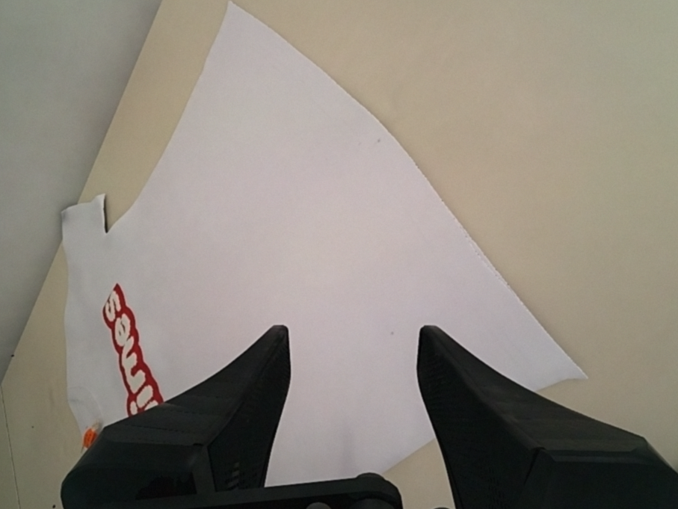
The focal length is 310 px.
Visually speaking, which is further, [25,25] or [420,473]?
[25,25]

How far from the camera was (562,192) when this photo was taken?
18.5cm

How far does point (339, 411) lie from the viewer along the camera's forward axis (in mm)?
251

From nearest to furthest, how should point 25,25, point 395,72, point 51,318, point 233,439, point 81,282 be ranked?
point 233,439, point 395,72, point 25,25, point 81,282, point 51,318

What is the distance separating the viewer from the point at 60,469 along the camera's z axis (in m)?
0.536

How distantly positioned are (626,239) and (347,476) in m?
0.244

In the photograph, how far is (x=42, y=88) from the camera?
42.8cm

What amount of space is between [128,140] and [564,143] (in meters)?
0.547

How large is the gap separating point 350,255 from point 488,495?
196mm

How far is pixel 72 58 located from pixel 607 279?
2.113ft

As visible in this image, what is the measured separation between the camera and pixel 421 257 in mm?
223

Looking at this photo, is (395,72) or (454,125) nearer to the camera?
(454,125)

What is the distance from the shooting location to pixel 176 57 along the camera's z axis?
41.2cm

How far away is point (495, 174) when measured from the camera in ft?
0.668

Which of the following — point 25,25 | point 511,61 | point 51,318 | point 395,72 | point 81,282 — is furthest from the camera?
point 51,318

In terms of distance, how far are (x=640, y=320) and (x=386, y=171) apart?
0.563 ft

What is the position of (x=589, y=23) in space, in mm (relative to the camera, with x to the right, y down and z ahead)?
(143, -132, 183)

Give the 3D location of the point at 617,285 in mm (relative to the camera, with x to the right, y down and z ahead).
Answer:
(147, 17, 170)

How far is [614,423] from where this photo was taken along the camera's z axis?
0.551 ft

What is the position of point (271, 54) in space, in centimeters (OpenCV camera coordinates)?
(-6.9, -20.2, 31.4)

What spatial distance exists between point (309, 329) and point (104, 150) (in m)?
0.504

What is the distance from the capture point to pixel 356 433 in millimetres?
242

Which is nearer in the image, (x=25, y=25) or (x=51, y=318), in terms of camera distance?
(x=25, y=25)
